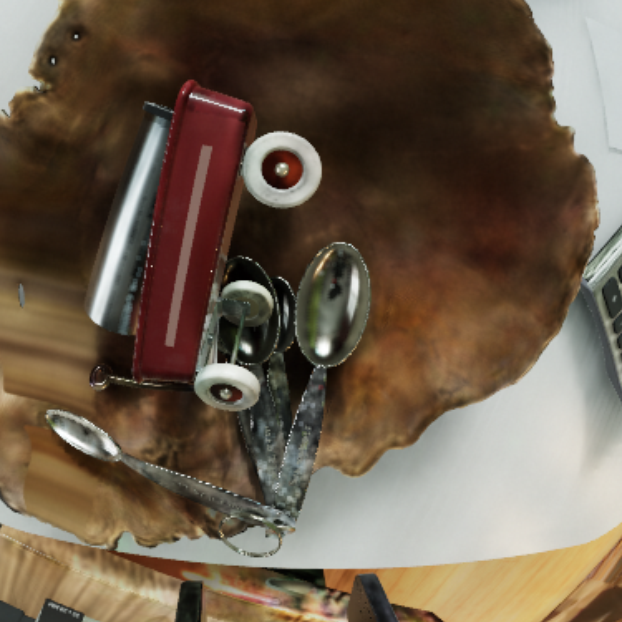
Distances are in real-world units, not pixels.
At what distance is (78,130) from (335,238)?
4.30 inches

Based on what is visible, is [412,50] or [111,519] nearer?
[412,50]

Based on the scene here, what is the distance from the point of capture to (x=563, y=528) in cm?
31.4

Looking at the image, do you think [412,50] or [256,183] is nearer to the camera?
[256,183]

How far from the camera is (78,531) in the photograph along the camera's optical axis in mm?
162

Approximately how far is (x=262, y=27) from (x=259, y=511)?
193 mm

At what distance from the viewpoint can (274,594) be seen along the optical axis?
33.8cm

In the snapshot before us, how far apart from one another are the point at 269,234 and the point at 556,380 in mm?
210

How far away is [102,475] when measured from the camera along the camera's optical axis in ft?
0.561

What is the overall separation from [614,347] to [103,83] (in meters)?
0.306

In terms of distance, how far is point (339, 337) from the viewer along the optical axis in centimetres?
17.3

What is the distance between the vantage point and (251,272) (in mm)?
166

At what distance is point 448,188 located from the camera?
0.528 feet

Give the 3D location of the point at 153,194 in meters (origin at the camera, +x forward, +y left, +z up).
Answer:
(0.118, 0.048, 0.038)

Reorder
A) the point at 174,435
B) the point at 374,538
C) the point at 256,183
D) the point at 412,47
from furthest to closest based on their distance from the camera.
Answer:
the point at 374,538 → the point at 174,435 → the point at 412,47 → the point at 256,183

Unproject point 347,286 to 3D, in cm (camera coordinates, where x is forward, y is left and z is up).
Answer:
(17.4, -1.6, 1.1)

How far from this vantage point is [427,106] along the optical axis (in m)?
0.144

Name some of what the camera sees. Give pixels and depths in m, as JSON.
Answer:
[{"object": "red toy wagon", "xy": [184, 219], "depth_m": 0.109}, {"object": "metal spoons", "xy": [330, 317], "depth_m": 0.175}]
